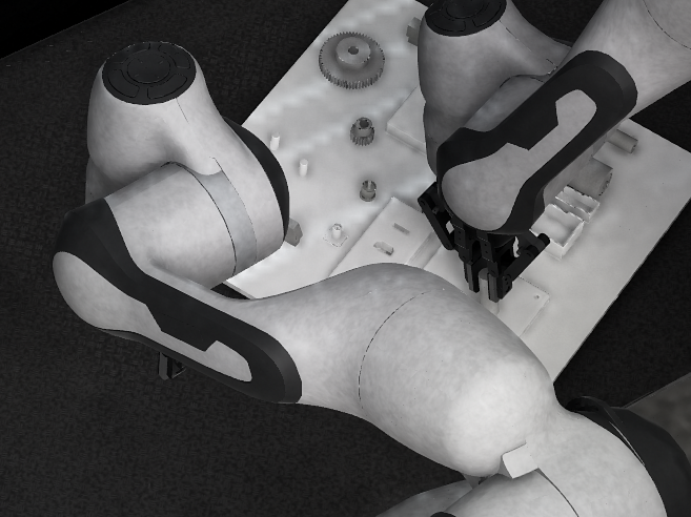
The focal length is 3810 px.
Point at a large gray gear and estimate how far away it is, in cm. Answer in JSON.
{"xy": [360, 57], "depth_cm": 359.0}
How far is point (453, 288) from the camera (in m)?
2.61
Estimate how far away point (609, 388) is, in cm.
343.5
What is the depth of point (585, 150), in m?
3.04
